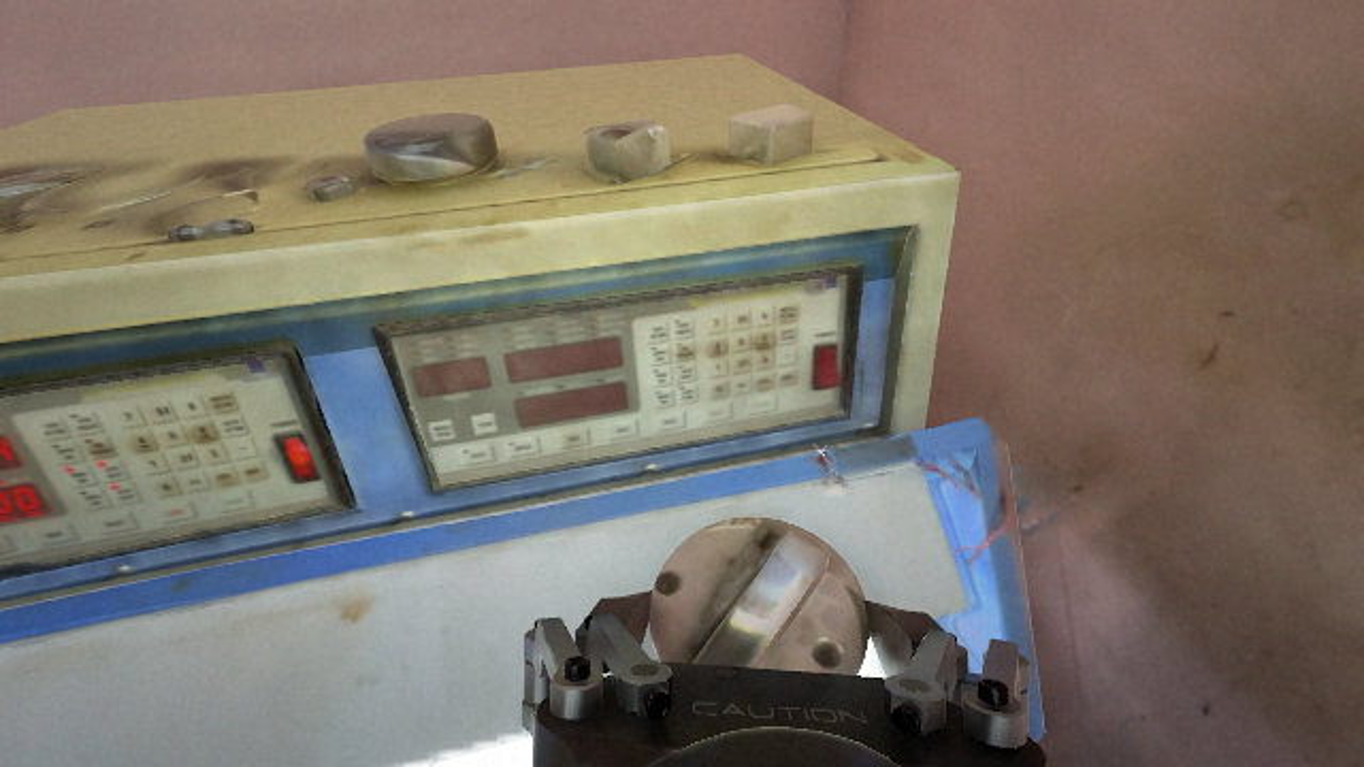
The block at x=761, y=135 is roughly 5cm across.
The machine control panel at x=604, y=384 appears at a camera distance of 33cm.
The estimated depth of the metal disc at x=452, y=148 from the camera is 31cm.
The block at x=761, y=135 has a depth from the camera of 32cm.
